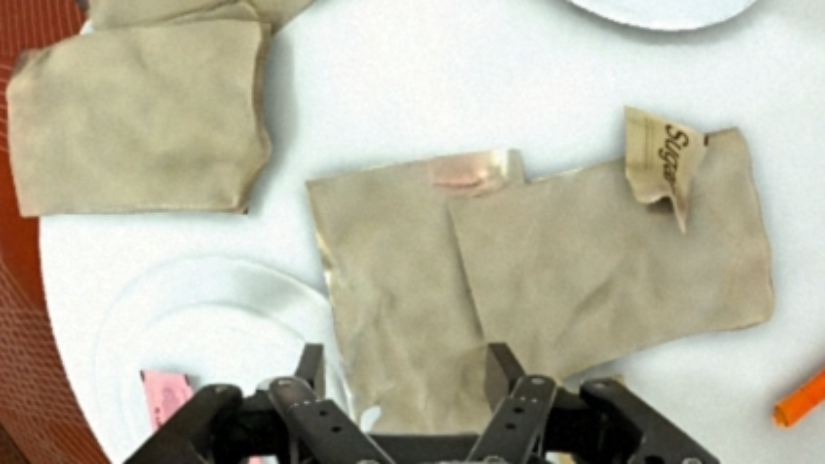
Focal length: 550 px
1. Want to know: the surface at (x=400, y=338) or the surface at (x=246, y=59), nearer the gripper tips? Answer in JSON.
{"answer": "surface at (x=400, y=338)"}
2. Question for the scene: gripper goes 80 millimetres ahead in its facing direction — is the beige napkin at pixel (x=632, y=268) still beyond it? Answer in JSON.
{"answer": false}
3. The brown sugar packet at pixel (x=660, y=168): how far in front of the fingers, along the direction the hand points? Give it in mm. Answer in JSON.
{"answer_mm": 47}
